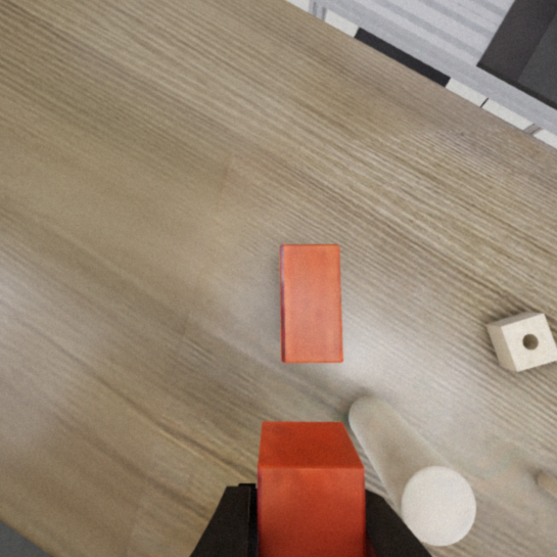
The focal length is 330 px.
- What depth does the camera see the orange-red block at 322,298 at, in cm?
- Maybe 17 cm.
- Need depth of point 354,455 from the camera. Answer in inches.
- Roughly 4 in from the viewpoint.
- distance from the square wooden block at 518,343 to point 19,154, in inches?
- Roughly 14 in.
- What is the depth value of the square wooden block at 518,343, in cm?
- It's 21 cm away.
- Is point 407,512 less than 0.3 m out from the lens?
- Yep.
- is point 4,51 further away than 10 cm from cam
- Yep.
